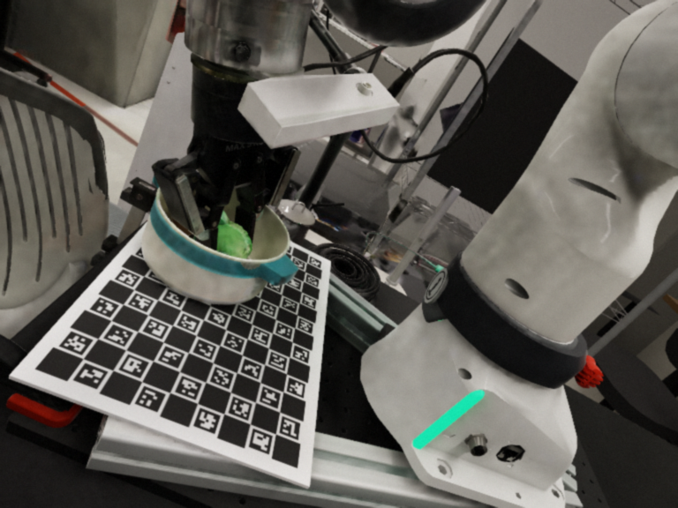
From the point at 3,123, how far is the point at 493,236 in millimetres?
493

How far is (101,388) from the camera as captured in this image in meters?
0.297

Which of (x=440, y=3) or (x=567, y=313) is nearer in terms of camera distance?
(x=440, y=3)

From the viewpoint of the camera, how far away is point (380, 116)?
358 mm

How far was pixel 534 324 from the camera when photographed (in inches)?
13.15

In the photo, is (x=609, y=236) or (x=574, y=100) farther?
(x=574, y=100)

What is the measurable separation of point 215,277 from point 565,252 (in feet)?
0.865

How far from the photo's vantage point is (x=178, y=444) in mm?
299

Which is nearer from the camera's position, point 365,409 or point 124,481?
point 124,481

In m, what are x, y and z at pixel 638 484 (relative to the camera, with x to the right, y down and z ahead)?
(0.431, 0.332, 0.666)

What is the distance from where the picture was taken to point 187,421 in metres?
0.309

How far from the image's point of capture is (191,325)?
37.7 centimetres

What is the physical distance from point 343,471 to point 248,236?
0.228m

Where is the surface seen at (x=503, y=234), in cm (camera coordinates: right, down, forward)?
(12.2, -1.5, 34.2)

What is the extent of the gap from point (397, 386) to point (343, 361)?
0.133m

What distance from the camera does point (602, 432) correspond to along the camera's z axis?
28.80 inches

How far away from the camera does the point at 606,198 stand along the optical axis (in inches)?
12.65

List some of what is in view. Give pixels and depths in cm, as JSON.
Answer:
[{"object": "small pot lid", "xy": [297, 214], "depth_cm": 60.3}]
